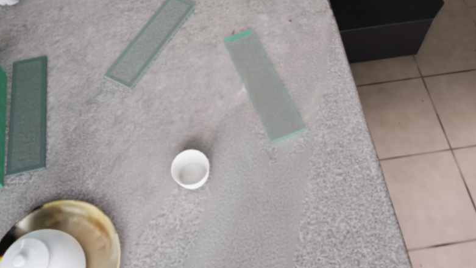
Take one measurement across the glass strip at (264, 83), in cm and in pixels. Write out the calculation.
Actual size: about 6.2 cm
Opposite edges: (248, 92), (277, 77)
Size in the image = sqrt((277 - 248)^2 + (92 - 77)^2) = 33 px
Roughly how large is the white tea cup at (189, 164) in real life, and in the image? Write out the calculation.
Actual size: about 6.0 cm
Opposite edges: (189, 149), (189, 188)
Size in the image = 188 - 149 = 39 px
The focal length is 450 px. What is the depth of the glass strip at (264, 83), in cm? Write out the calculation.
Distance = focal length * actual size / size in the image = 450 * 6.2 / 33 = 84.5 cm
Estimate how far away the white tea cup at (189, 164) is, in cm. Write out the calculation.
Distance = focal length * actual size / size in the image = 450 * 6.0 / 39 = 69.2 cm
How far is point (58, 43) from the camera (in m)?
0.878
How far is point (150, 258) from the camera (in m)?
0.663
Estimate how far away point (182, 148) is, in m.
0.754
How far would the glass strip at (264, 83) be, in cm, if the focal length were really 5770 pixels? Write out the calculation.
Distance = focal length * actual size / size in the image = 5770 * 6.2 / 33 = 1084.1 cm
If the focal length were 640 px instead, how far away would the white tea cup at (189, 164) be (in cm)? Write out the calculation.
Distance = focal length * actual size / size in the image = 640 * 6.0 / 39 = 98.5 cm
